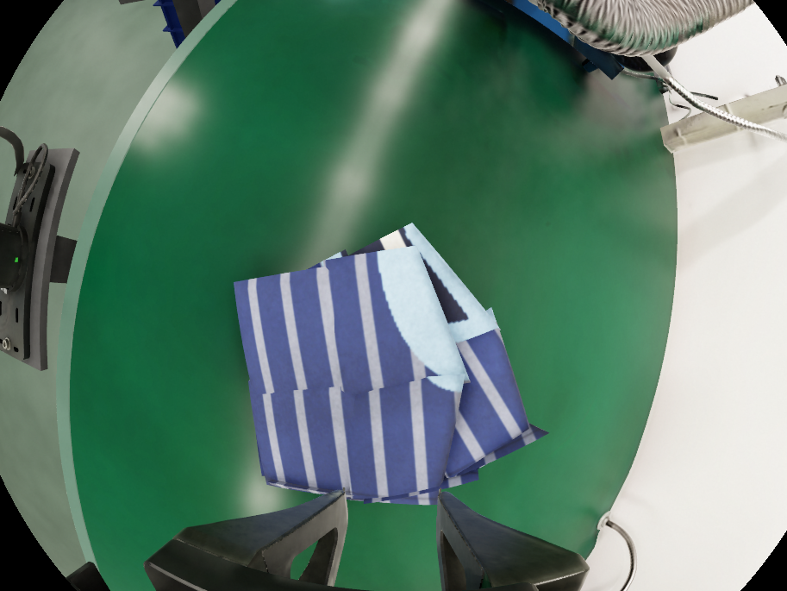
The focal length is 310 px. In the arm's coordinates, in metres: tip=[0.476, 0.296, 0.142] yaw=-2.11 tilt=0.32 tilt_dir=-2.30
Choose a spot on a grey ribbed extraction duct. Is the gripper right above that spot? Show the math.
Grey ribbed extraction duct: at (588, 18)
Going straight down, the gripper lands at: (358, 428)
Gap right in the image ~ 0.157 m
Gap up in the image ~ 0.301 m
Image right, in the arm's axes = (cos(yaw), sin(yaw)) = (cos(-2.11), sin(-2.11)) = (-0.513, -0.858)
Image up, in the arm's axes = (-sin(yaw), cos(yaw)) = (0.858, -0.513)
Move = gap right * image right + gap up * image up = 0.157 * (-0.513, -0.858) + 0.301 * (0.858, -0.513) = (0.178, -0.289) m
Target = tip + move = (0.476, 0.296) + (0.178, -0.289) = (0.654, 0.007) m
Distance to move = sqrt(0.178**2 + (-0.289)**2) = 0.339 m
Lined up (within 0.02 m)? 0.339 >= 0.02, so no
